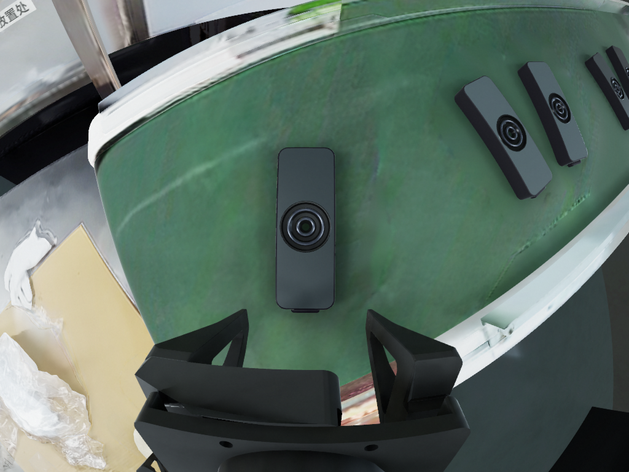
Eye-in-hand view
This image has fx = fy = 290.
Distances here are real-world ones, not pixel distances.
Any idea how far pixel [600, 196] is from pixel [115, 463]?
about 89 centimeters
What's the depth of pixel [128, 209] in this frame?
about 24 centimeters
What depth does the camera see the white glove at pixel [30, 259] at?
about 36 centimeters
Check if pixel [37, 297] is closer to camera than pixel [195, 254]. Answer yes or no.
no
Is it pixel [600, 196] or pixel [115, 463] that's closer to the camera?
pixel [600, 196]
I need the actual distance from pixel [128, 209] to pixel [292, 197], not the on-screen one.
about 16 centimeters
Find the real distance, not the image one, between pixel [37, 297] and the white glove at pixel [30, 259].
about 7 centimeters
